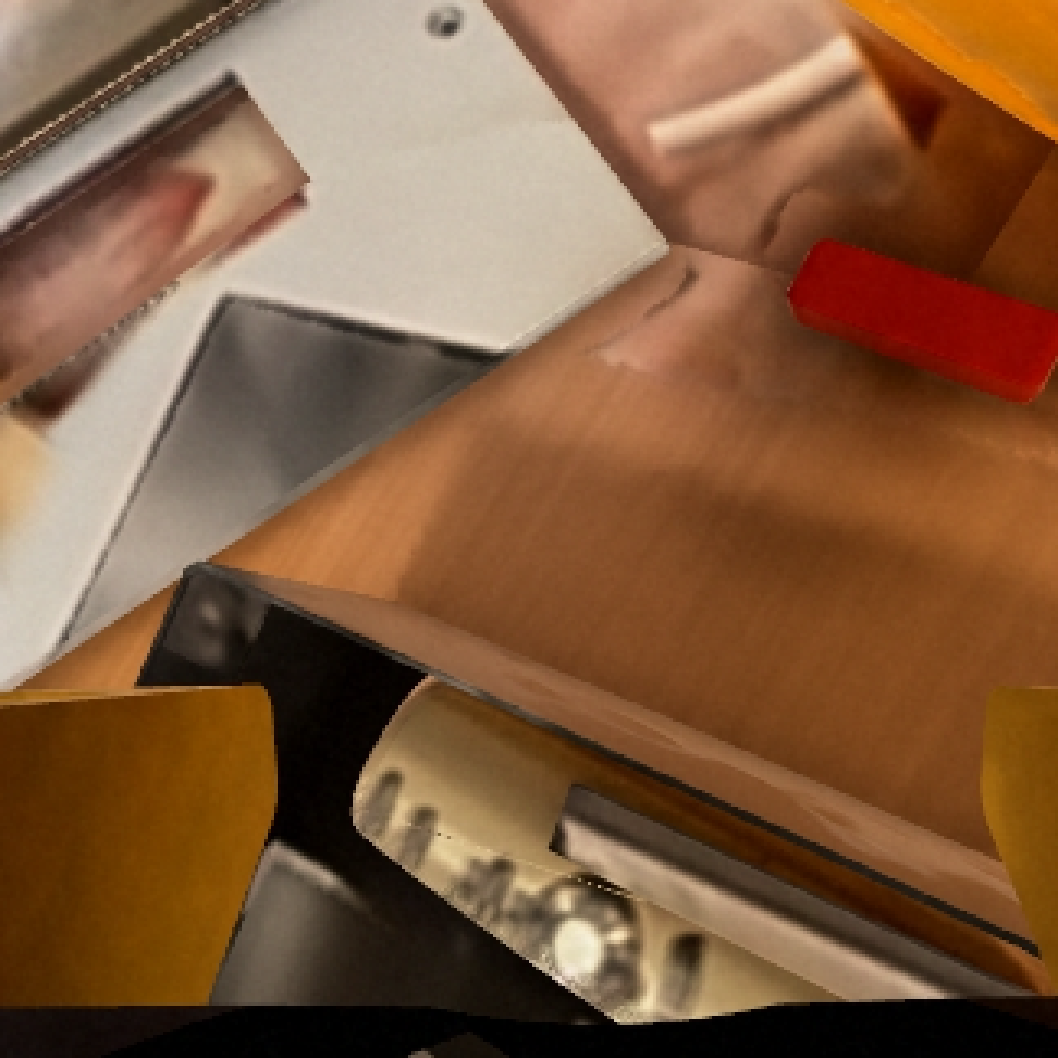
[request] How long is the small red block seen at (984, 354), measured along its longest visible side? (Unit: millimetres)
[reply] 53 millimetres.
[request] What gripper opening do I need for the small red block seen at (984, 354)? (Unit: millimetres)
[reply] 19 millimetres.
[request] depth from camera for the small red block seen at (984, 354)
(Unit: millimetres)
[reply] 173 millimetres.
